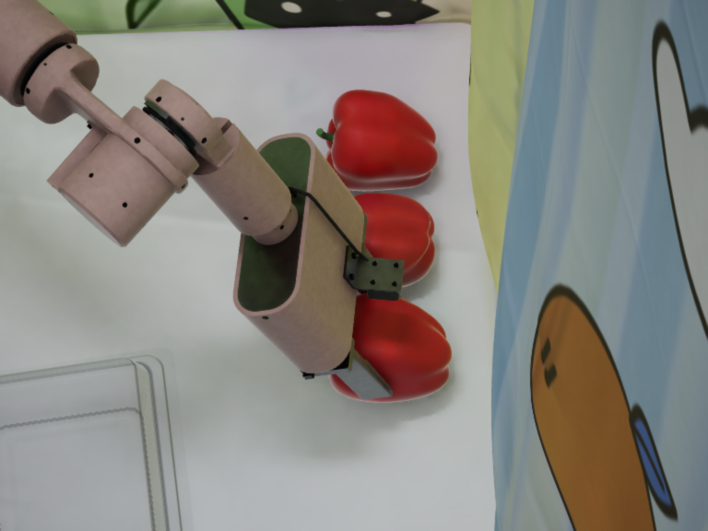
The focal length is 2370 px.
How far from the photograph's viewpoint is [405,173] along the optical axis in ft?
6.32

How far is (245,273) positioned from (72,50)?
211mm

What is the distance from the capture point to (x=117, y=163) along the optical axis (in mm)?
1558

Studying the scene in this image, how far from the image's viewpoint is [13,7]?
5.244 ft

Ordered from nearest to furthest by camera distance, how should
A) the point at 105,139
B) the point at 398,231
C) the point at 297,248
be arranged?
the point at 105,139 < the point at 297,248 < the point at 398,231

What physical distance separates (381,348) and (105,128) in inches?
13.36

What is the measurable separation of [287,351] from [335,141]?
10.21 inches

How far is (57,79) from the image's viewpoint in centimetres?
158.1

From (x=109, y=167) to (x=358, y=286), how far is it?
26.3 cm

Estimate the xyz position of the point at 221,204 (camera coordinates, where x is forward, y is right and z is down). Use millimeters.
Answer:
(1644, -92, -42)

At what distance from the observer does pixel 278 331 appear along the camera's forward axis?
168.5 cm

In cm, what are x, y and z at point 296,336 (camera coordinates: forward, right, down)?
(169.1, -4.1, 5.1)

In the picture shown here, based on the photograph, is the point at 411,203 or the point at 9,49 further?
the point at 411,203

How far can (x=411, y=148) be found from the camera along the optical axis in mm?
1918

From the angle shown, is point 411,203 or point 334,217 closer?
point 334,217

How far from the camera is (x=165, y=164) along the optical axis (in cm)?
156.0

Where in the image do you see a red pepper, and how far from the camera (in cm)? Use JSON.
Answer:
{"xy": [363, 160], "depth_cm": 190.2}

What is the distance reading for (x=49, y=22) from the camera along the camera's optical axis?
1600 millimetres
